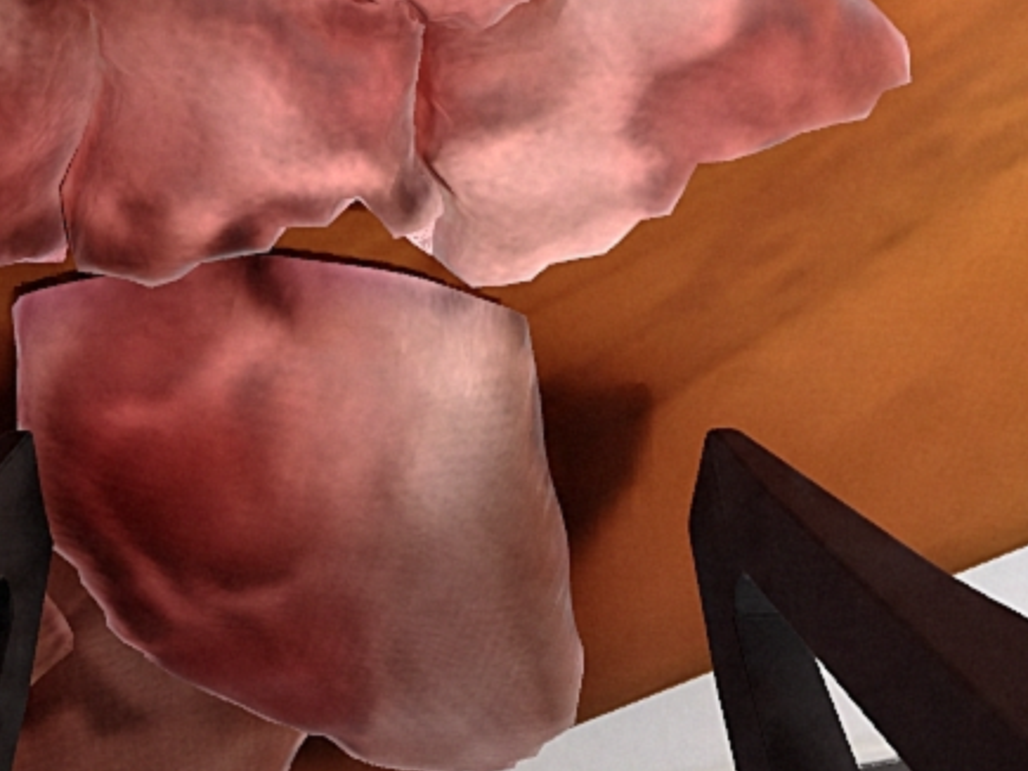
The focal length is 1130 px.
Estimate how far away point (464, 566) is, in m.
0.12
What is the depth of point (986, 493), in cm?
13.6
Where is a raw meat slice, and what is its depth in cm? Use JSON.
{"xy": [211, 407], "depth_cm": 10.7}
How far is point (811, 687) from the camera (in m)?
0.10
